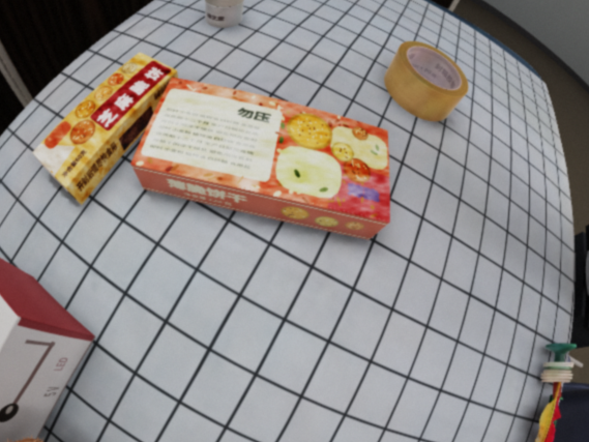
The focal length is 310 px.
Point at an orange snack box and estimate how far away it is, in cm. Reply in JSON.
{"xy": [295, 168], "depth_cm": 23.2}
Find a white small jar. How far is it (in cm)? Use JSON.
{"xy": [229, 17], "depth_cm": 34.2}
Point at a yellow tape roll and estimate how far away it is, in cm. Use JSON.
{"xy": [414, 71], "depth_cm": 30.5}
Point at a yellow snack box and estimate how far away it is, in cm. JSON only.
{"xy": [84, 143], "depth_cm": 22.1}
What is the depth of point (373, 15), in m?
0.43
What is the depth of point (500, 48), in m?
0.50
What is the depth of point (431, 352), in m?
0.23
